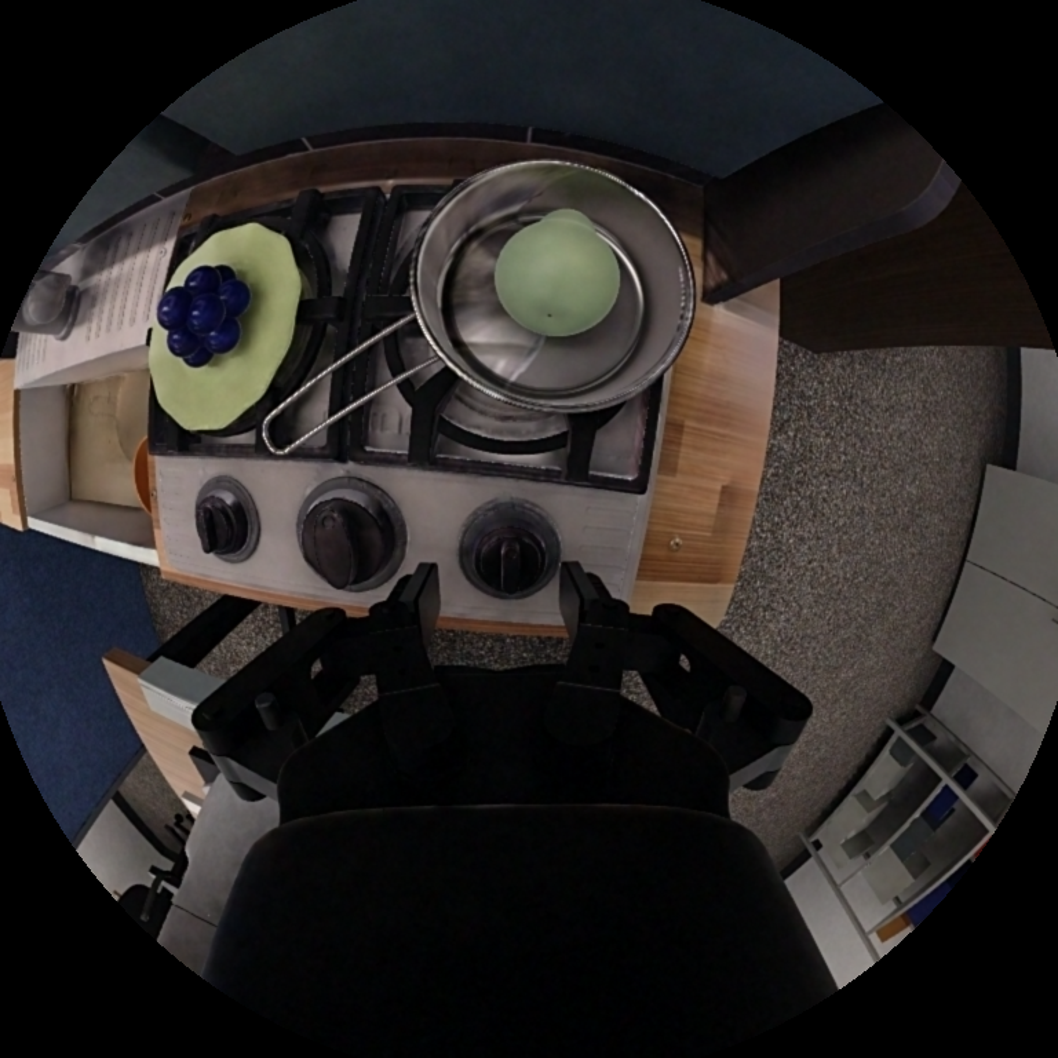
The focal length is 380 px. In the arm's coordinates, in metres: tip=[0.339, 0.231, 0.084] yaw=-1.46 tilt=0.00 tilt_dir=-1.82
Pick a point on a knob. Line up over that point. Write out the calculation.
Knob: at (498, 546)
Where the gripper would land: (499, 571)
Gap right in the image: about 0.000 m
Gap up in the image: about 0.012 m
Image right, in the arm's axes = (cos(yaw), sin(yaw)) = (cos(-1.46), sin(-1.46)) = (0.111, -0.994)
Image up, in the arm's axes = (-sin(yaw), cos(yaw)) = (0.994, 0.111)
Move = gap right * image right + gap up * image up = 0.000 * (0.111, -0.994) + 0.012 * (0.994, 0.111) = (0.012, 0.001) m
New position = tip + move = (0.339, 0.231) + (0.012, 0.001) = (0.351, 0.232) m
Distance to move = sqrt(0.012^2 + 0.001^2) = 0.012 m
Already lined up (within 0.02 m)? 0.012 < 0.02, so yes
